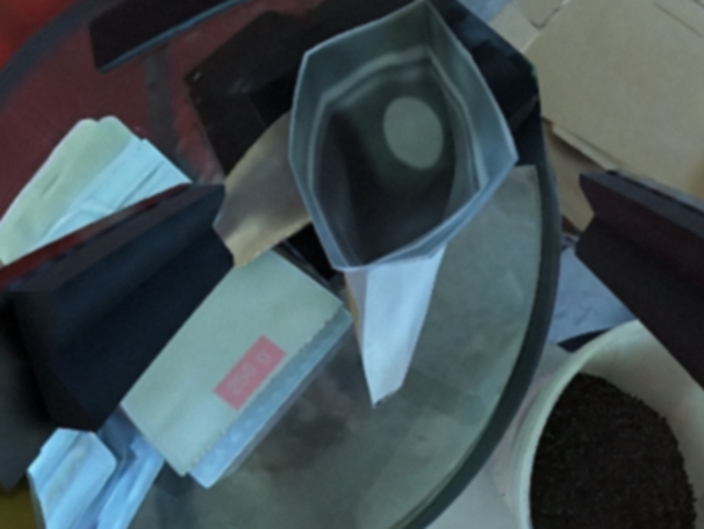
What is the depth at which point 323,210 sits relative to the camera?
15.3 cm

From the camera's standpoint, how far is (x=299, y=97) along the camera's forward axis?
132mm

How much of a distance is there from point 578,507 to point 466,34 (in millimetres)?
438

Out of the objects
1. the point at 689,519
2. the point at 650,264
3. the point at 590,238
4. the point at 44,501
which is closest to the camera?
the point at 650,264

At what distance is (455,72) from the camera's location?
13.7 centimetres

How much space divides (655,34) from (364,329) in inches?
22.81

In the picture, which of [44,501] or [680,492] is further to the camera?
[680,492]

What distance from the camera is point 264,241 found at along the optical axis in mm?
281

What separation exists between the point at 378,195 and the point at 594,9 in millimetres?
531

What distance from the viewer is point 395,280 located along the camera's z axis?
18.6cm

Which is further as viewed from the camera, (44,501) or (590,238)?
(44,501)

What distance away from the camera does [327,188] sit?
0.162 m

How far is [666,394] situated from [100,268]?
1.840 ft

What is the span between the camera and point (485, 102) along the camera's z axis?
12.9cm

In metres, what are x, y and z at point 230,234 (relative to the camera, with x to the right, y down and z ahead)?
(-0.069, -0.017, 0.287)

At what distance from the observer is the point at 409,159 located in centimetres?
17.9

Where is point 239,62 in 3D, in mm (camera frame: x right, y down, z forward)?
(-92, -159, 384)
